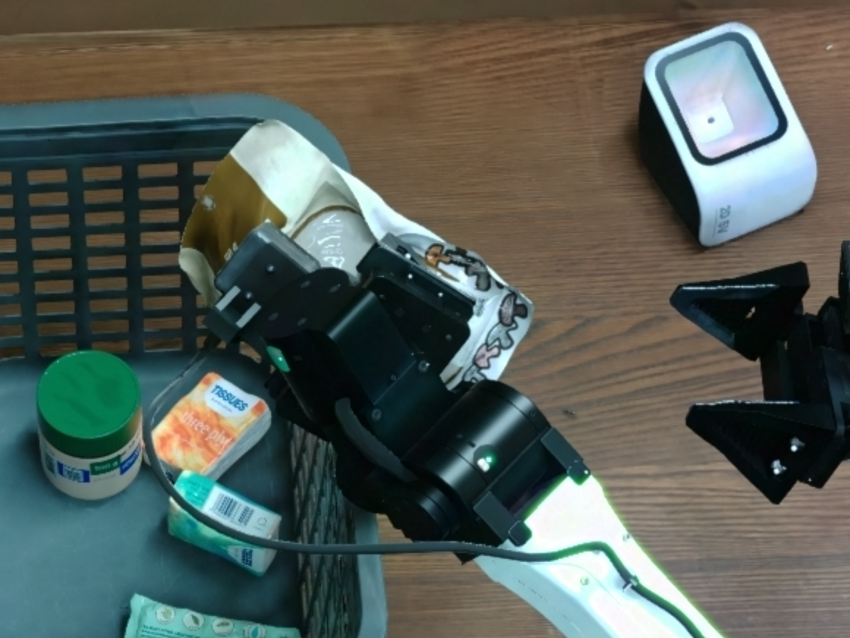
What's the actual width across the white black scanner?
Roughly 0.4 feet.
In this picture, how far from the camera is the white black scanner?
Roughly 9.5 feet.
